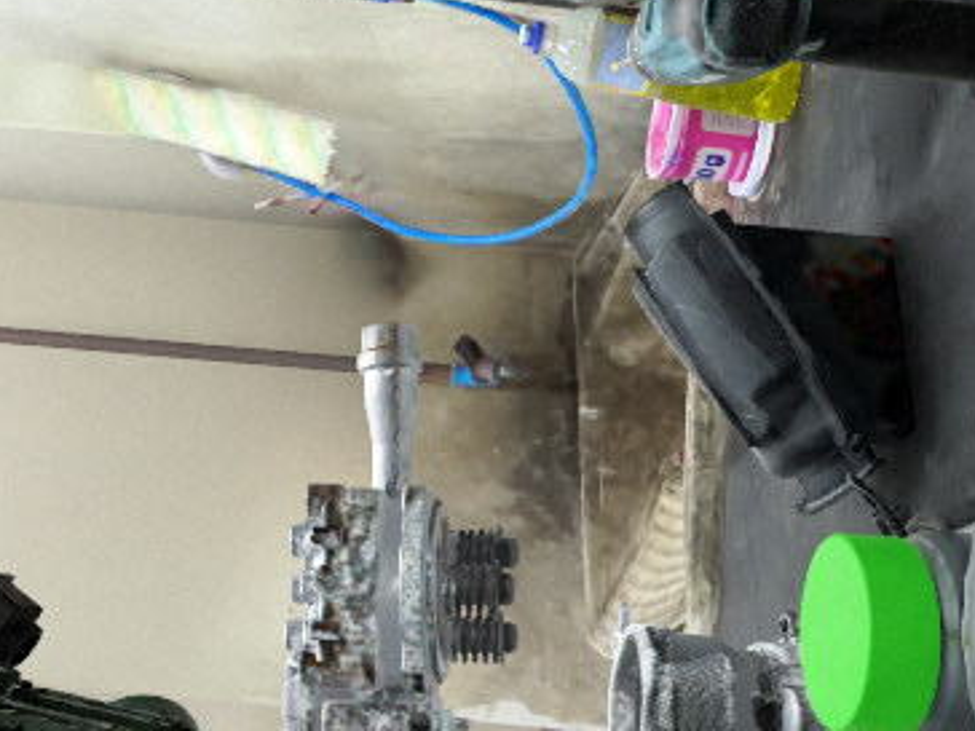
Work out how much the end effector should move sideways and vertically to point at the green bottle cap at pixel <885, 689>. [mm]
right 91, down 127
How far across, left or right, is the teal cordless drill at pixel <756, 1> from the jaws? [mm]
right 120
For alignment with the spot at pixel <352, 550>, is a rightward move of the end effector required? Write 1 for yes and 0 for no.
0
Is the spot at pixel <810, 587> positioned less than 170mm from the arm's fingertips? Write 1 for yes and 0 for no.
0
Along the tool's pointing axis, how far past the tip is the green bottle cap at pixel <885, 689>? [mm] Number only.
132
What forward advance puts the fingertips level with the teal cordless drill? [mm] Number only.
426
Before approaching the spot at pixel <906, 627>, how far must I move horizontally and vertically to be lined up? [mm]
right 95, down 115
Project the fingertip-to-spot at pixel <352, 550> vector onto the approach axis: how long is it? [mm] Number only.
264
